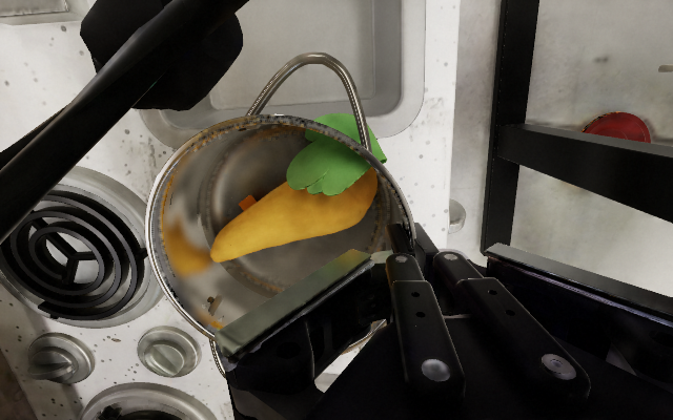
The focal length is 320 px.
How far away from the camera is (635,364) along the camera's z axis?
80mm

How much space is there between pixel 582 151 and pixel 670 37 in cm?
50.9

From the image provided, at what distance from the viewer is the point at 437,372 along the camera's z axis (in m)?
0.067

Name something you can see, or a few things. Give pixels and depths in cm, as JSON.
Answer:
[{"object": "hob knob", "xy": [163, 351], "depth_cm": 26.9}, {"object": "carrot plush toy", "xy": [341, 177], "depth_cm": 14.5}]

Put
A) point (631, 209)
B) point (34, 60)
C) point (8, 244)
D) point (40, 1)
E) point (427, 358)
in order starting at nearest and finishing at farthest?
point (427, 358), point (40, 1), point (34, 60), point (8, 244), point (631, 209)

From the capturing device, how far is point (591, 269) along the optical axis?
2.964ft

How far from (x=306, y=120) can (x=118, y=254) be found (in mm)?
188

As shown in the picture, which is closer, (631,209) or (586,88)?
(586,88)

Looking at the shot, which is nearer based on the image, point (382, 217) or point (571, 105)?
point (382, 217)

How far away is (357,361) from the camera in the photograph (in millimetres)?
81

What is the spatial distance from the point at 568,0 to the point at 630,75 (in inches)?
9.00

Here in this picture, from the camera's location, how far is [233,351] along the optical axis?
7.6 centimetres

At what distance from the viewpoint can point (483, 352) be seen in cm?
8.0

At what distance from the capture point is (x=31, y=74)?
20.7cm

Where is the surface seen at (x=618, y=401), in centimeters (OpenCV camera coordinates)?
(5.8, 3.9, 6.6)

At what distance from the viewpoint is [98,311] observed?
0.828ft

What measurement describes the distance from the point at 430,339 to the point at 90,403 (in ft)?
1.180

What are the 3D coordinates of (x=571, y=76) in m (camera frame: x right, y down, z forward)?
(0.533, -0.304, 0.734)
